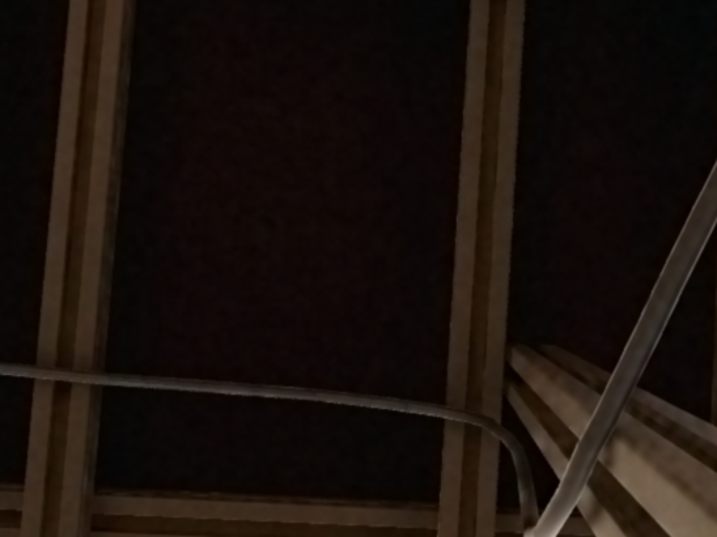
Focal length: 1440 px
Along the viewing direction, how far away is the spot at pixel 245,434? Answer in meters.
roughly 0.568 m
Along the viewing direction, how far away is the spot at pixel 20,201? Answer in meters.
roughly 0.574 m
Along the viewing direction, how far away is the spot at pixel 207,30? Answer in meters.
roughly 0.571 m
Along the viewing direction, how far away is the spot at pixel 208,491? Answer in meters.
roughly 0.568 m
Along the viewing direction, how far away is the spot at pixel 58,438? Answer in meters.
roughly 0.538 m
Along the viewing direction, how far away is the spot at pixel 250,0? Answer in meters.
roughly 0.570 m
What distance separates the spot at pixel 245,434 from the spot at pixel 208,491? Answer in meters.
roughly 0.025 m
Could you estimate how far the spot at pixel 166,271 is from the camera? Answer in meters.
roughly 0.571 m
